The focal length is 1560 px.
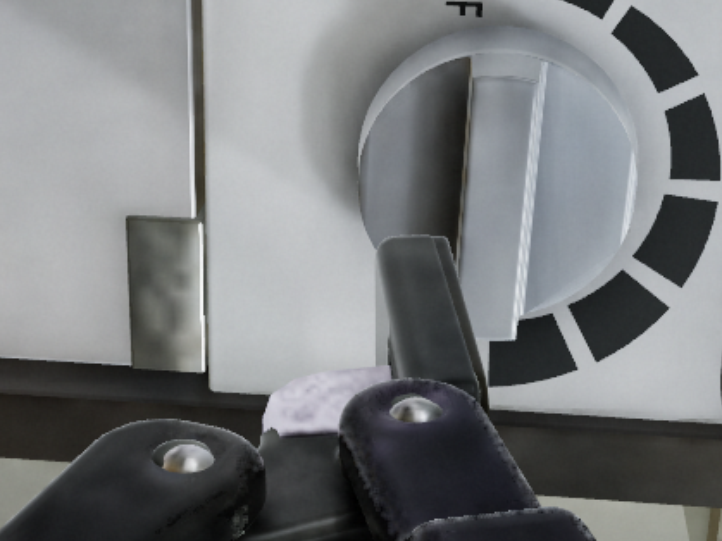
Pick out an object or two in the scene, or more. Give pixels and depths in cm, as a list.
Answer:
- hob knob (528, 116): 20.2 cm

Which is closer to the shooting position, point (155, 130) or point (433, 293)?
point (433, 293)

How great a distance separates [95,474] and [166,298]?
0.416 feet

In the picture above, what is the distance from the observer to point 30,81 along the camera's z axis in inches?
9.11

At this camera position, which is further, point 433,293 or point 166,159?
point 166,159

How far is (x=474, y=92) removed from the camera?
7.94 inches

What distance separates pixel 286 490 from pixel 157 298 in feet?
0.398

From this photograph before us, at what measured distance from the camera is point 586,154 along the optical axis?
21.4cm

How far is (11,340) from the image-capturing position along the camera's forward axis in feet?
0.814

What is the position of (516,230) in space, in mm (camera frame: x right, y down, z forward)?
(21, -5, 208)

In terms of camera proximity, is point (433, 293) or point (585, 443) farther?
point (585, 443)

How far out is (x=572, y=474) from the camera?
0.243 metres

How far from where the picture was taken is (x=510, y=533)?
0.101m

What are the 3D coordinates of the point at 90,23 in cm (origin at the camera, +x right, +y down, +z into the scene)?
(-4.0, -3.6, 22.7)

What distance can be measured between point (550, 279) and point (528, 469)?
0.121 feet

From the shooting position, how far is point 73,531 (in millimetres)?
109

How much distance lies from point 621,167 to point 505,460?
4.10 inches

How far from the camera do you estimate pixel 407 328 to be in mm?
144
